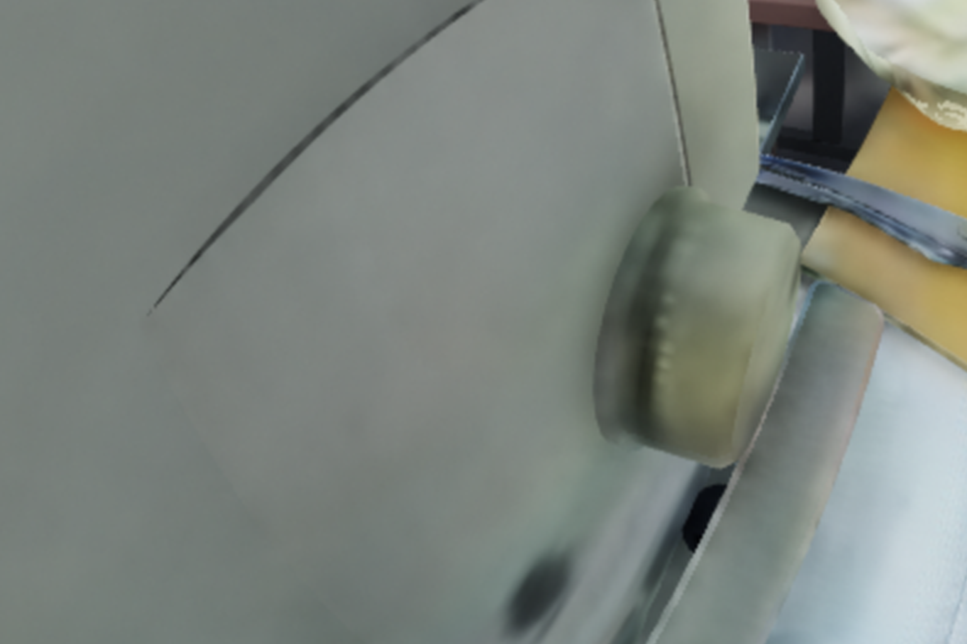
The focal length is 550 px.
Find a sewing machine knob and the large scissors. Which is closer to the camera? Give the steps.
Sewing machine knob: at (662, 341), depth ≈ 7.8 cm
Large scissors: at (899, 214), depth ≈ 21.2 cm
Compare the depths: 7.8 < 21.2
Closer to the camera: sewing machine knob
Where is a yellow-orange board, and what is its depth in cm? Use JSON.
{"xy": [946, 324], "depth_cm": 18.6}
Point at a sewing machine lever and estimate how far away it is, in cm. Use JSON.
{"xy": [782, 486], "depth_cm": 11.1}
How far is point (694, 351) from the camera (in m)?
0.076
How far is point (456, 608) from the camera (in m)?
0.070
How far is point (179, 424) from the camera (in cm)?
3.3
